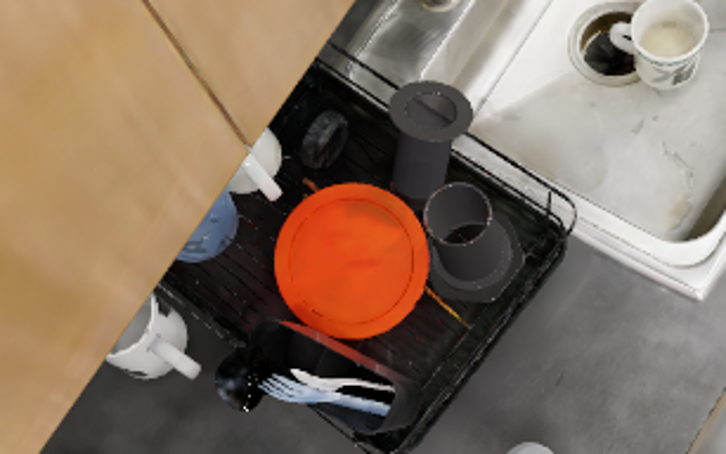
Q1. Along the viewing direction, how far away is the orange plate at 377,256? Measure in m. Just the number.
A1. 1.3

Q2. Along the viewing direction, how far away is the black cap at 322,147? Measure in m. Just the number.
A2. 1.3

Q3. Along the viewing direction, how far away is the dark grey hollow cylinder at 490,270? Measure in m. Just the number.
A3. 1.2

